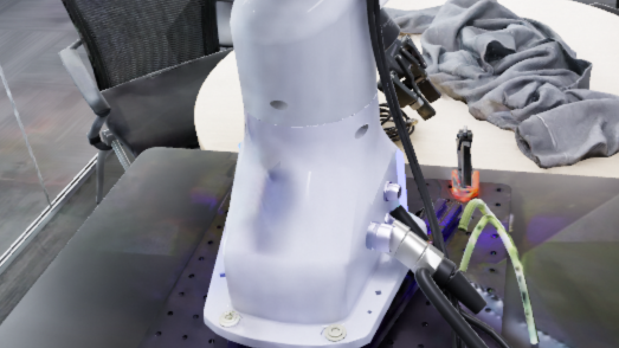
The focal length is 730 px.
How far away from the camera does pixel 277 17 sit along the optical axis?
0.517 meters

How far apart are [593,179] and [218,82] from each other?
0.887 meters

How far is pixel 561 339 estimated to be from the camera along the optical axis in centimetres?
61.3

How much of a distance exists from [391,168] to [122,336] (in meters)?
0.289

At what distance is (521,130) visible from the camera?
115.8 centimetres

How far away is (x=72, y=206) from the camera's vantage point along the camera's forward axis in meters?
2.513

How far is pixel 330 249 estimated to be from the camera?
1.789 ft

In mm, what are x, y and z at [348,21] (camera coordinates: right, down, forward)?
(28, -108, 520)

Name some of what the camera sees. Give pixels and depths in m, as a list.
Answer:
- cord [483, 328]: 0.604 m
- grey sweatshirt [522, 84]: 1.225 m

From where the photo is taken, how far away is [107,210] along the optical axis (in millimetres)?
833

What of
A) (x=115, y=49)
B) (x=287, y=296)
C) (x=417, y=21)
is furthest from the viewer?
(x=115, y=49)

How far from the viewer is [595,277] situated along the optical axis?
66.8 cm

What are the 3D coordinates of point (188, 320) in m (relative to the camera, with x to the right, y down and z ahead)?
(-0.109, 0.132, 0.658)

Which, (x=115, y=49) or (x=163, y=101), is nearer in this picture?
(x=163, y=101)

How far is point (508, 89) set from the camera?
4.009 feet

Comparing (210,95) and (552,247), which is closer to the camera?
(552,247)

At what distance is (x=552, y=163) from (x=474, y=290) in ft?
2.048

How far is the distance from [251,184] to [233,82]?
0.944 metres
